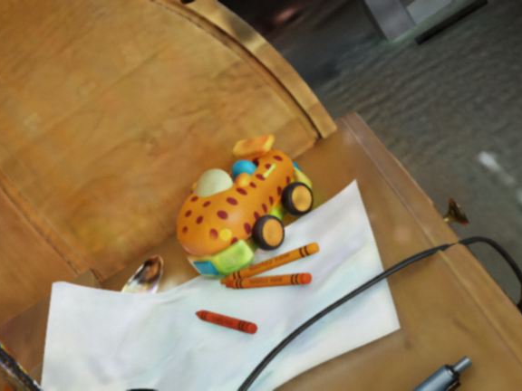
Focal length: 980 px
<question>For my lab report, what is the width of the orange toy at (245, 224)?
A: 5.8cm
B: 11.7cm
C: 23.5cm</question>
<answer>B</answer>
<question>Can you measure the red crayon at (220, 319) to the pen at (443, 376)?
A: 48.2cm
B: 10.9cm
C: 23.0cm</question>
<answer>C</answer>
